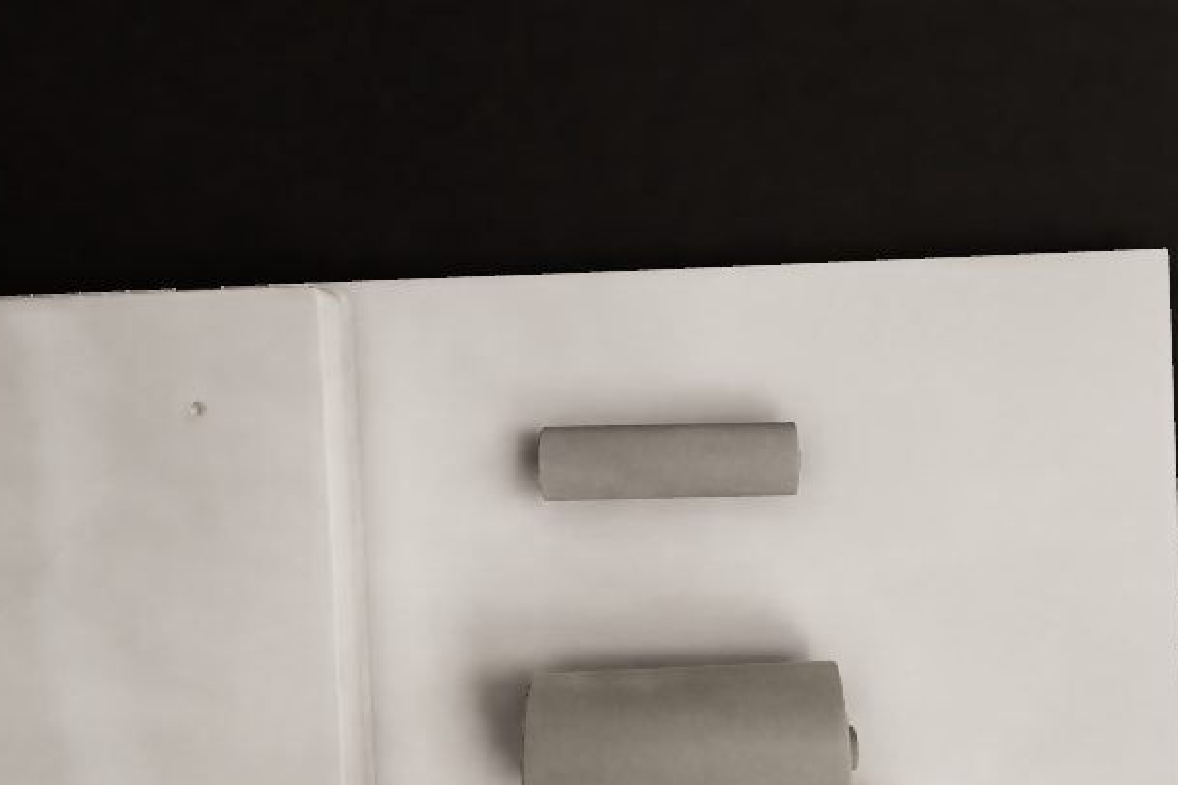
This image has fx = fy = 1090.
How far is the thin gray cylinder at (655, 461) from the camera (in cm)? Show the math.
Real size ≈ 5.0 cm
Endpoints: (537, 464), (800, 458)
Size in the image = √((800 − 537)² + (464 − 458)²) = 263 px
Distance from the camera = focal length × real size ÷ size in the image = 1090 × 5.0 ÷ 263 = 20.7 cm
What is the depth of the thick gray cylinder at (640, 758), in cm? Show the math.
Real size ≈ 5.9 cm
Endpoints: (522, 764), (858, 748)
Size in the image = √((858 − 522)² + (764 − 748)²) = 336 px
Distance from the camera = focal length × real size ÷ size in the image = 1090 × 5.9 ÷ 336 = 19.1 cm
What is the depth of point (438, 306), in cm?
21.9
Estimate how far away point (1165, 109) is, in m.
0.228
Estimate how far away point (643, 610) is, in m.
0.221
